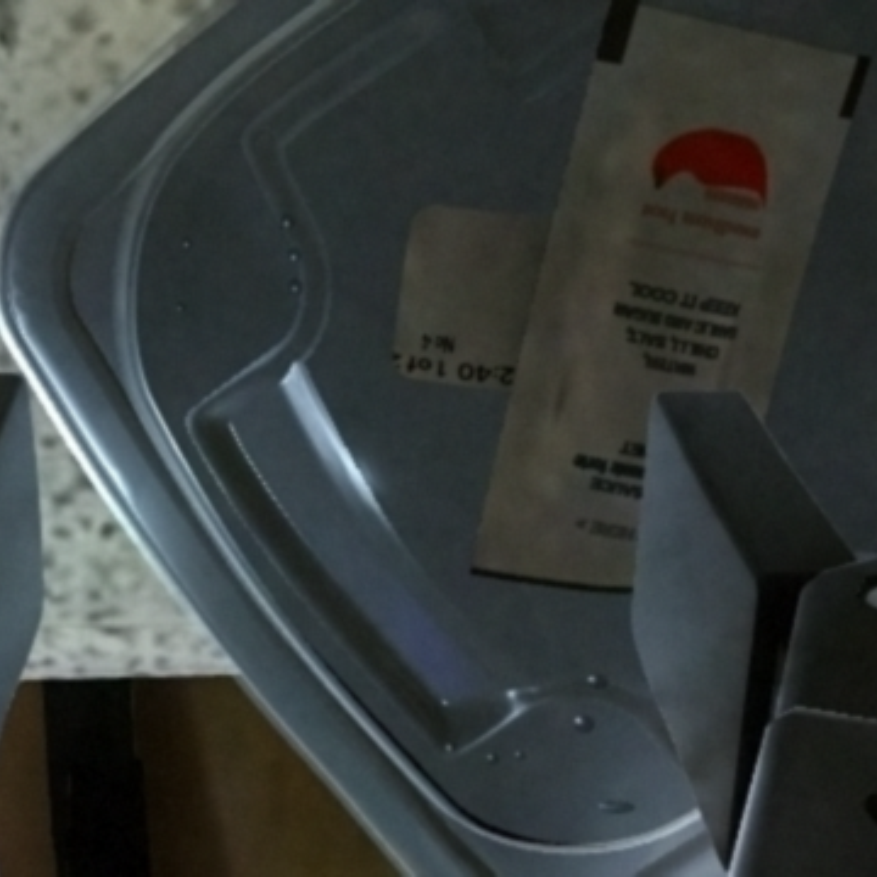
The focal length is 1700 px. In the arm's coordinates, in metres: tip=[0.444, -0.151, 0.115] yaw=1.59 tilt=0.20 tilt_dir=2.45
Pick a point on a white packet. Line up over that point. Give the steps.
White packet: at (624, 281)
Spot straight below the gripper: (245, 312)
Offset right in the image ≈ 0.053 m
Offset up in the image ≈ 0.005 m
Image right, in the arm's axes = (cos(yaw), sin(yaw)) = (cos(1.59), sin(1.59)) = (-0.019, 1.000)
Image up, in the arm's axes = (-sin(yaw), cos(yaw)) = (-1.000, -0.019)
Move = offset right * image right + offset up * image up = 0.053 * (-0.019, 1.000) + 0.005 * (-1.000, -0.019) = (-0.006, 0.053) m
Target = tip + move = (0.444, -0.151) + (-0.006, 0.053) = (0.438, -0.098) m
Distance to move = sqrt((-0.006)^2 + 0.053^2) = 0.053 m
Lined up before the move (within 0.02 m)? 0.053 >= 0.02, so no
